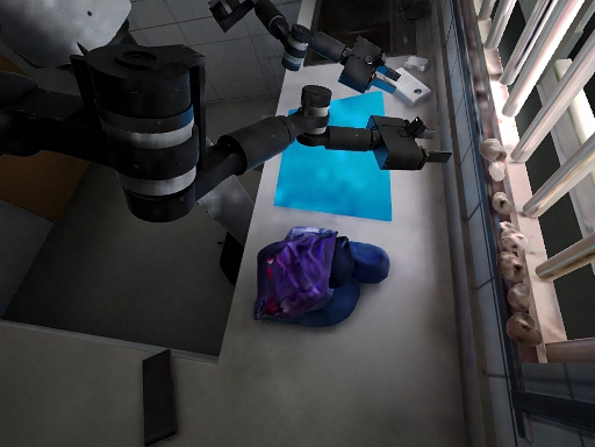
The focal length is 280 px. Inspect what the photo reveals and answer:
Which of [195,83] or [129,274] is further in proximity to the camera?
[129,274]

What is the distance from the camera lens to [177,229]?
1846 mm

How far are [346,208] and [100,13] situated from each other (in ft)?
2.137

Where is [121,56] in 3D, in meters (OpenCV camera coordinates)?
(-0.138, -0.130, 0.219)

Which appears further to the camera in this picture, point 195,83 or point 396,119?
point 396,119

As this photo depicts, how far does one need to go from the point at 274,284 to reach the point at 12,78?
17.82 inches

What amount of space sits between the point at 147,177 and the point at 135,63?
0.093 metres

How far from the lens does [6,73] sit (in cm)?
24.1

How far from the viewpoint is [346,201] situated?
2.511 ft

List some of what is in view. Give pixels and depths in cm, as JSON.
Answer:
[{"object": "dark blue cloth", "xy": [378, 264], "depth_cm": 59.0}, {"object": "flat black slab", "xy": [163, 406], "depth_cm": 63.3}]

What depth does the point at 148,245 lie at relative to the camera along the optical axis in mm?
1843

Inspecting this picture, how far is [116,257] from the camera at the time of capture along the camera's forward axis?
6.081ft

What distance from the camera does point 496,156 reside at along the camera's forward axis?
0.486 metres

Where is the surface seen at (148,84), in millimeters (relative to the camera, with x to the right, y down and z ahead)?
(-112, -104, 211)

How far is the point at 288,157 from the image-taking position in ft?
2.888

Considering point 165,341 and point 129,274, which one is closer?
point 165,341

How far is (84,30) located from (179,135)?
1.490 feet

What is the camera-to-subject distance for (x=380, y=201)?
0.744m
